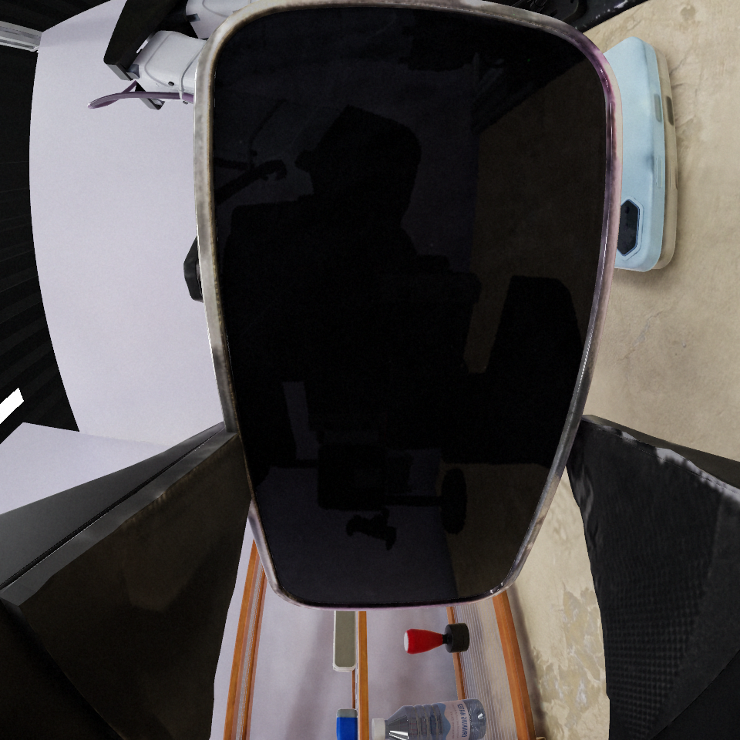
Vertical offset of the small round stamp at x=453, y=643 w.r.t. gripper axis, gripper frame. 13.0 in down
Left or right: where is the small round stamp at x=453, y=643 relative to the jaws? right
